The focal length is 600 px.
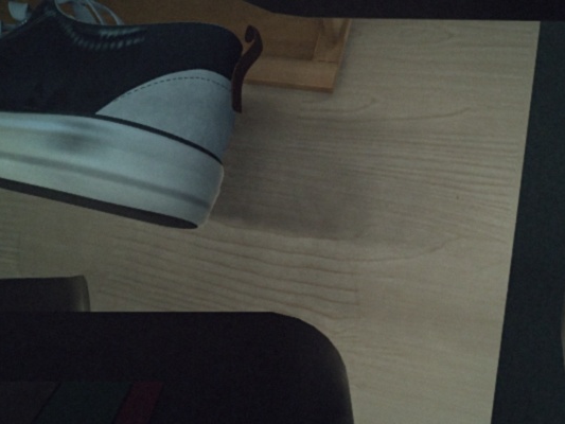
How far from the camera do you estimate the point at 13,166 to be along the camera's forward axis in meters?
0.251

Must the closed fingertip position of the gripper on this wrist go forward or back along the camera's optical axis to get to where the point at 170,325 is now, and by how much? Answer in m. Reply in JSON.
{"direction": "back", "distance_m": 0.082}

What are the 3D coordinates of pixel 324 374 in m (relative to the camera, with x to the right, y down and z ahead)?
(0.003, 0.010, 0.036)

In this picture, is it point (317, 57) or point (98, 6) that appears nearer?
point (98, 6)

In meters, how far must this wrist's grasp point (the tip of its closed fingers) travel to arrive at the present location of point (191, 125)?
0.136

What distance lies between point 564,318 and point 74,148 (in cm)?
18.5

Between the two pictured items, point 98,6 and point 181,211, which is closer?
point 181,211

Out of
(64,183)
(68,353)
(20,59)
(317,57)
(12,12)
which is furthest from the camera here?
(317,57)

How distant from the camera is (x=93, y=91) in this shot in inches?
9.59

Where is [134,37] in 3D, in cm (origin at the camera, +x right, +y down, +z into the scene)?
(-6.1, -7.2, 25.0)

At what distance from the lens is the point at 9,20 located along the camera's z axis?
530 millimetres

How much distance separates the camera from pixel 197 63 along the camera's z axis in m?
0.243

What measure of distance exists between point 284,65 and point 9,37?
0.220 metres

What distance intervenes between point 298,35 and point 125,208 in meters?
0.272

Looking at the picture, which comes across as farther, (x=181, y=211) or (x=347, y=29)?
(x=347, y=29)

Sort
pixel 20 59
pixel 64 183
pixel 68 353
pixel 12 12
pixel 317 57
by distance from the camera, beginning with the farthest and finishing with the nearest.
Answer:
pixel 317 57 > pixel 12 12 > pixel 20 59 > pixel 64 183 > pixel 68 353

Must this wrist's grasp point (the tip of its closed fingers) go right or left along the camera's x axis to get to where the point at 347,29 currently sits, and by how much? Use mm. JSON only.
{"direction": "right", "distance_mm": 41}

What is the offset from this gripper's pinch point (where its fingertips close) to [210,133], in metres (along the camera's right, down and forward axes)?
(-0.037, -0.051, 0.122)

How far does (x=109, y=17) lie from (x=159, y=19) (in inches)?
1.78

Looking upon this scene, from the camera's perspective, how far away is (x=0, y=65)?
0.264 meters

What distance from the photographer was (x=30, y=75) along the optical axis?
0.843ft

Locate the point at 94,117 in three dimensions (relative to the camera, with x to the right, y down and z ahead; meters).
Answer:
(-0.073, -0.037, 0.238)

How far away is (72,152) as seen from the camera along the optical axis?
23.6cm

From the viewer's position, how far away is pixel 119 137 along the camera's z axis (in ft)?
0.764

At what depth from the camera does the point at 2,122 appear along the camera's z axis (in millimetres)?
255

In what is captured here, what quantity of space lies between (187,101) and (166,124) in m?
0.012
